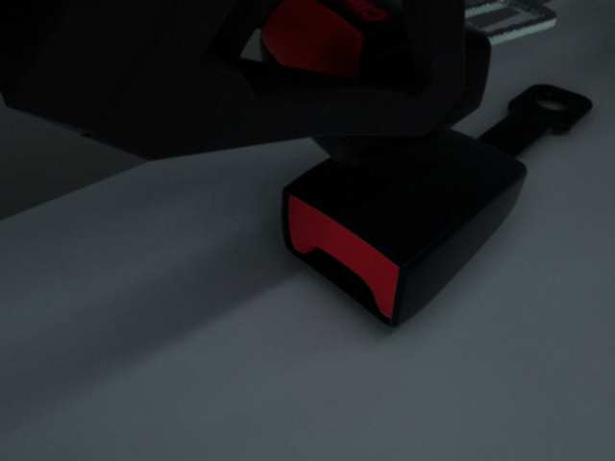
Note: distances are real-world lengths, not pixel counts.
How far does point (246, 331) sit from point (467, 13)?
0.395 feet

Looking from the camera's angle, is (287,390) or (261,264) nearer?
(287,390)

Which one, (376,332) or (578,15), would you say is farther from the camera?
(578,15)

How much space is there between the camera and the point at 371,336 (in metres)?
0.144

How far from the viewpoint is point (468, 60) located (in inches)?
4.46

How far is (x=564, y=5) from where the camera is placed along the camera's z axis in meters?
0.290

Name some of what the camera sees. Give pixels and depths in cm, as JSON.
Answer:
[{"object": "black seat belt buckle", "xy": [366, 252], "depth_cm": 13.0}]

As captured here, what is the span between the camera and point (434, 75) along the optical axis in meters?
0.098

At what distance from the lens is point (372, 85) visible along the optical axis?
9.6 cm

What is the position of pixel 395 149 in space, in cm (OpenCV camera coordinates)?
(2.9, -2.7, 15.6)

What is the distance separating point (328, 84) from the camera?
3.37 inches

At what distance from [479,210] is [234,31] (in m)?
0.097

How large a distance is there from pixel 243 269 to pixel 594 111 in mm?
174

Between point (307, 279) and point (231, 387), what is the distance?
4.4cm

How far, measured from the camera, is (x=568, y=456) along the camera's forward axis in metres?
0.118

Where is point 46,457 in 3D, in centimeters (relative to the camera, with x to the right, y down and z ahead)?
(-7.0, 6.1, 12.6)

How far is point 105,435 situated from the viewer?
0.129m

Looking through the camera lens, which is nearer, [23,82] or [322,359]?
[23,82]
